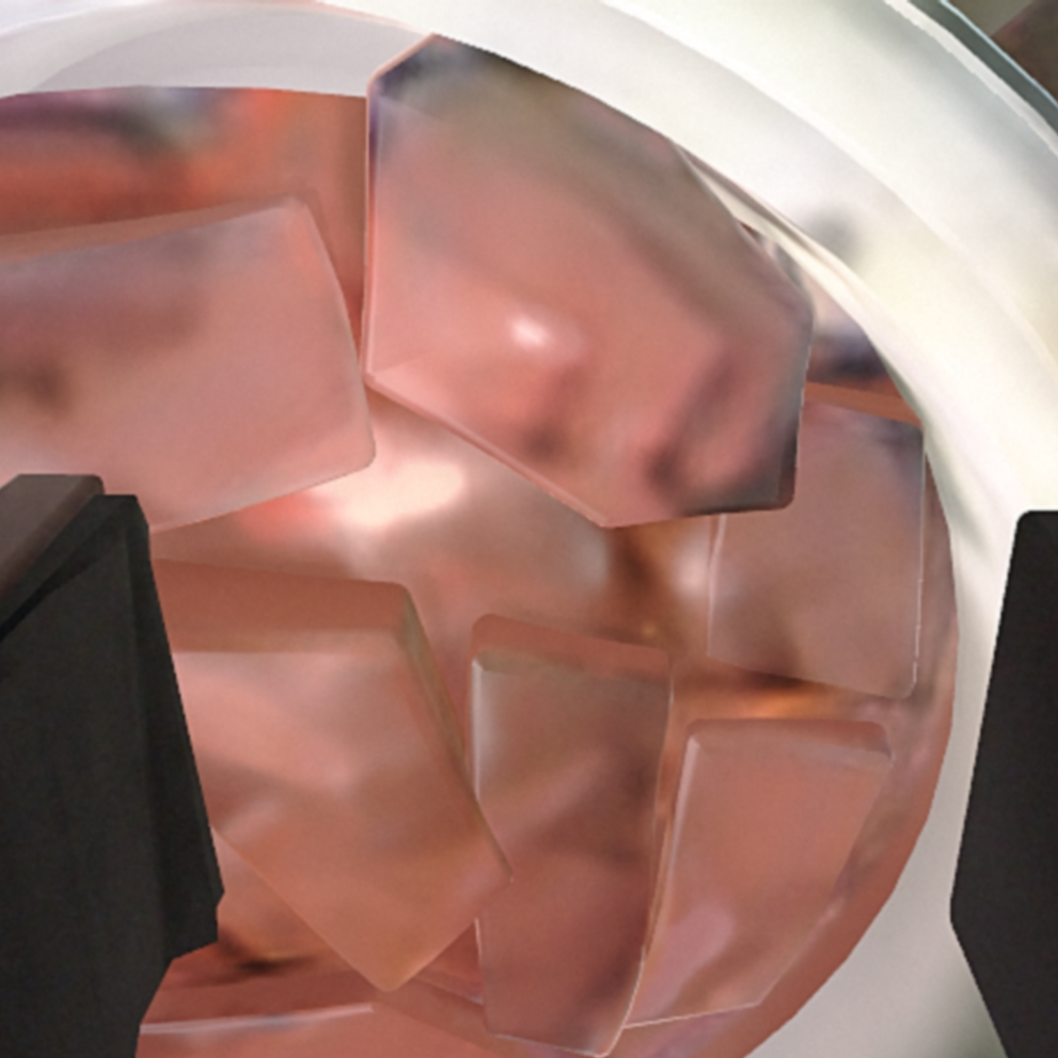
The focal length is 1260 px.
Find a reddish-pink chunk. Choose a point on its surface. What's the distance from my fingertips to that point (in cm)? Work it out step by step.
Where the fingertips would meet: pixel (579, 720), depth ≈ 6.7 cm
Reddish-pink chunk: pixel (571, 342), depth ≈ 10.2 cm
Ahead = object depth − fingertip depth = 10.2 − 6.7 = 3.5 cm
Right of the fingertips ≈ 0.1 cm
Down from the fingertips ≈ -2.6 cm
Distance = √(ahead² + right² + down²) = √(3.5² + 0.1² + (-2.6)²) = 4.4 cm
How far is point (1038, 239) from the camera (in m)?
0.082
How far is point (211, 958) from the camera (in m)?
0.139
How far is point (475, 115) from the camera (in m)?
0.092
